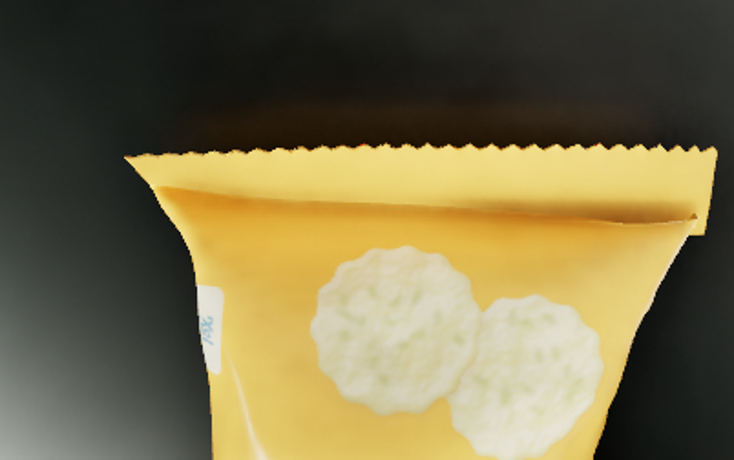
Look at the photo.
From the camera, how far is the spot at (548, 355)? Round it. 0.12 metres, roughly.
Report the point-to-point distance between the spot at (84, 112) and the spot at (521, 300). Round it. Close to 0.07 metres.
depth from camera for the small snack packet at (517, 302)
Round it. 0.12 metres from the camera.
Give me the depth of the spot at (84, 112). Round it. Roughly 0.14 metres from the viewpoint.
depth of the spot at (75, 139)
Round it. It's 0.14 metres away.
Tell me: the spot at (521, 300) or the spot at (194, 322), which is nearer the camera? The spot at (521, 300) is closer to the camera.
